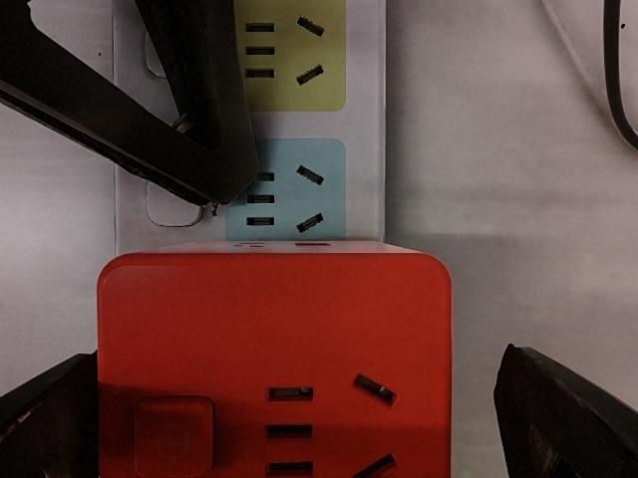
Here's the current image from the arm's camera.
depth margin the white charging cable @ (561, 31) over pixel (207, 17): 5.7 centimeters
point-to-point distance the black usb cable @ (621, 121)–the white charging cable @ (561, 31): 3.7 centimeters
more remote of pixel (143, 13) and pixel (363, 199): pixel (363, 199)
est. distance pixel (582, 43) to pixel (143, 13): 14.2 centimeters
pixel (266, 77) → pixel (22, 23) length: 7.3 centimeters
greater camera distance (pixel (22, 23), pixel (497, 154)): pixel (497, 154)
